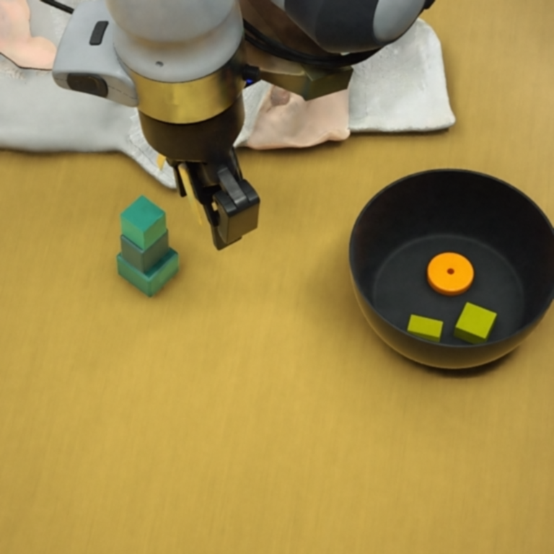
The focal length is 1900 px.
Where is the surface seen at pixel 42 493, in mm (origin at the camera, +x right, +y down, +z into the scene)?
(-181, 167, 1469)

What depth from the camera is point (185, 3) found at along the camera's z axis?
46.73 inches

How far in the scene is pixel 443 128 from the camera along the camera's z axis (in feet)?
5.43

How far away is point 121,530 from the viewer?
1.45 metres

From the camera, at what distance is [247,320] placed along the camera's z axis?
1.56 meters

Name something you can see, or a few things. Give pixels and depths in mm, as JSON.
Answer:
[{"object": "orange disc", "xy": [438, 265], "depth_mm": 1574}, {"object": "grey-teal block", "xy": [131, 251], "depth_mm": 1529}, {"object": "yellow-green block", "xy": [479, 327], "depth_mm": 1536}, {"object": "teal block", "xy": [158, 277], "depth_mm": 1551}]

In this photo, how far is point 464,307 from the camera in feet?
5.13

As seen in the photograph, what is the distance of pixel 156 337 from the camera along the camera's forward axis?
1547mm

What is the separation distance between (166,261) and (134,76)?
0.31 meters

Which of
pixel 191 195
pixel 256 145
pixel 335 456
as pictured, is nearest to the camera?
pixel 191 195

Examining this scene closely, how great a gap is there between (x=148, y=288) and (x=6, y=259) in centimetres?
12.7

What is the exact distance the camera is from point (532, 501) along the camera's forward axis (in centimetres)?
147.4

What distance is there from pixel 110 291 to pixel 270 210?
15.6cm

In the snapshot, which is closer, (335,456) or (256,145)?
(335,456)

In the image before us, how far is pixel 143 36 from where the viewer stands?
1.22 metres

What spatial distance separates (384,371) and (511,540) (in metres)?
0.17

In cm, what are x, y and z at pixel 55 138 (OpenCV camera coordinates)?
(-19.0, -11.9, 163.3)

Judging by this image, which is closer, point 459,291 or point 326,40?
point 326,40
